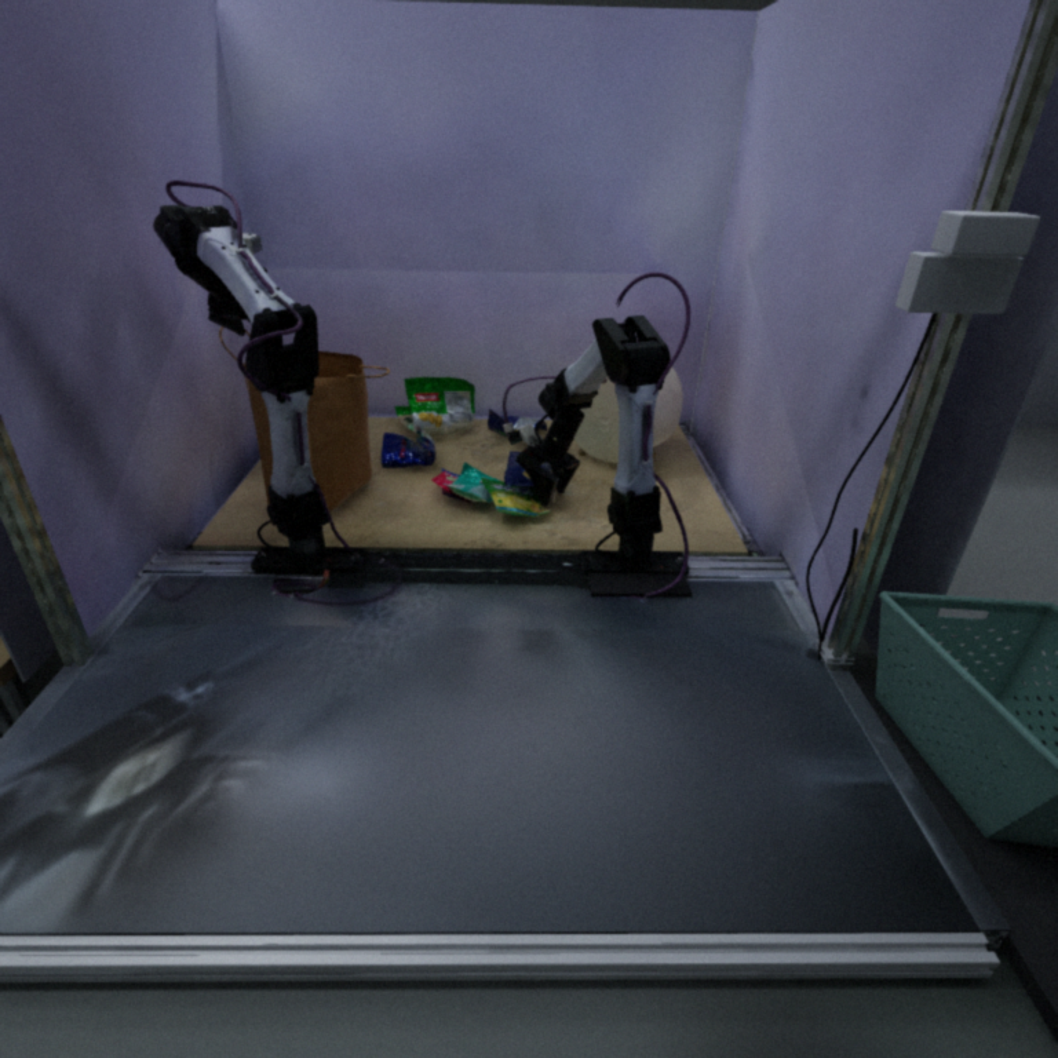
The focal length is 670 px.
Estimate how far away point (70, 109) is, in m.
1.01
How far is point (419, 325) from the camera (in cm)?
181.5
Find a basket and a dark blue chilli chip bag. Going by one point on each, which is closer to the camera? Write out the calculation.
Basket: pixel (1004, 787), depth ≈ 75.5 cm
Dark blue chilli chip bag: pixel (394, 444), depth ≈ 165.4 cm
Depths: 75.5 < 165.4
Closer: basket
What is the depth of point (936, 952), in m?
0.67
